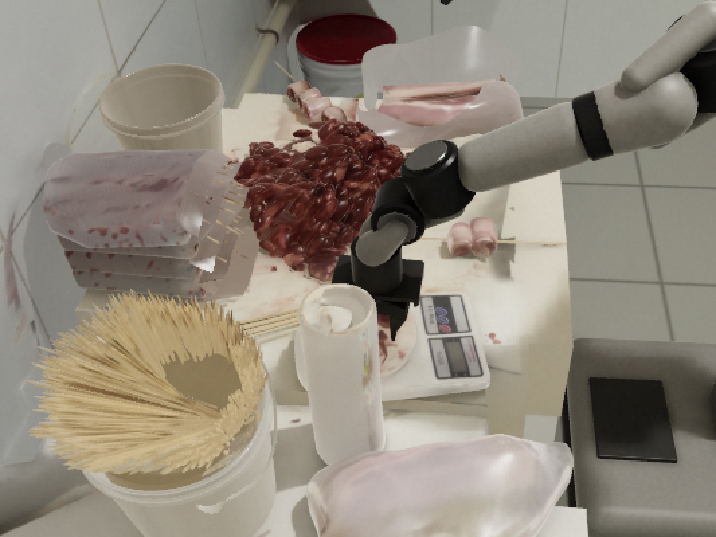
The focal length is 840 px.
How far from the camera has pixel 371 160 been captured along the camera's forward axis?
128.4 centimetres

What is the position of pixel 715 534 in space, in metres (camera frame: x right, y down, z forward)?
(0.640, 0.477, 1.477)

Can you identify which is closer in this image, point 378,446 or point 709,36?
point 709,36

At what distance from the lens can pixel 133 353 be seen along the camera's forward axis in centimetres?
83.0

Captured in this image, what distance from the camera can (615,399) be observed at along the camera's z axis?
167.6 cm

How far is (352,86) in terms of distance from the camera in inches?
99.89

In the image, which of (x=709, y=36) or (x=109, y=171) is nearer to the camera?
(x=709, y=36)

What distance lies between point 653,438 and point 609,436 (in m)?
0.084

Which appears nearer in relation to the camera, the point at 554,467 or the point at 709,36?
the point at 709,36

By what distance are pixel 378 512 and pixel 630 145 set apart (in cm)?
43.0

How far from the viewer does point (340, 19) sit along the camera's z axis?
2.690 metres

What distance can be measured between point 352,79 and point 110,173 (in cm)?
150.4

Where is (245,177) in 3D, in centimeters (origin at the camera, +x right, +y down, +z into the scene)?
(-17.7, -14.2, 131.9)

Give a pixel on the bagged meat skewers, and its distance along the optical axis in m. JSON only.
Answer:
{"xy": [184, 179], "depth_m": 1.087}

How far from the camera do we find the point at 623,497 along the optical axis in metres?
1.520

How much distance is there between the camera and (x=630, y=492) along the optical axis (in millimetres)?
1527

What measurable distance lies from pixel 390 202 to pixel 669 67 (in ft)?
0.962

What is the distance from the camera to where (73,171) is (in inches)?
44.60
